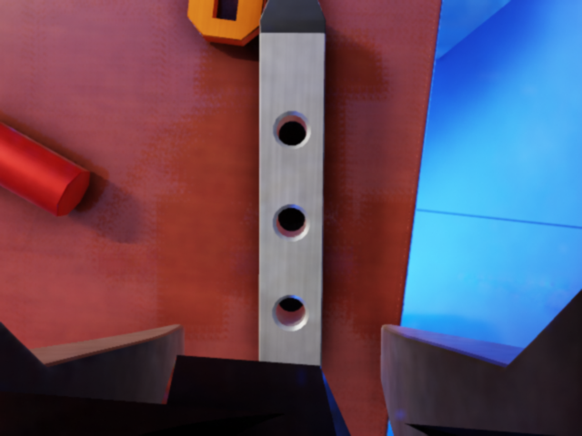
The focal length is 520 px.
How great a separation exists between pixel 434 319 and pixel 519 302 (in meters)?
0.151

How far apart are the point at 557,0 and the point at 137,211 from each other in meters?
0.942

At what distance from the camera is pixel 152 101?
0.125 m

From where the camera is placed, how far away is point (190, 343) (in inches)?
5.11

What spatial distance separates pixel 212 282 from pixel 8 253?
5.1cm

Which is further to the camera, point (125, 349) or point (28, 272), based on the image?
point (28, 272)

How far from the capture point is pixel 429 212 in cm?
88.6

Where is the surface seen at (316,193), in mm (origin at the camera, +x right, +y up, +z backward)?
(6, 5, -112)

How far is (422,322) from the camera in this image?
90.3 cm

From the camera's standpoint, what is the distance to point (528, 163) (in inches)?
34.56

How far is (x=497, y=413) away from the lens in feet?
0.203

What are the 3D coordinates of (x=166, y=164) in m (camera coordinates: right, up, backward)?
(-0.030, 0.013, -0.126)

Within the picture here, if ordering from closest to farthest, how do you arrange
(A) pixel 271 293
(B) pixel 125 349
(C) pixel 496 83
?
(B) pixel 125 349 < (A) pixel 271 293 < (C) pixel 496 83

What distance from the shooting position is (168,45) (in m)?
0.124

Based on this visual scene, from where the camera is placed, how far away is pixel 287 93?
0.110m

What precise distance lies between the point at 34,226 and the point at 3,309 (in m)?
0.023

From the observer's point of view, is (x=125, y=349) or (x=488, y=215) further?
(x=488, y=215)
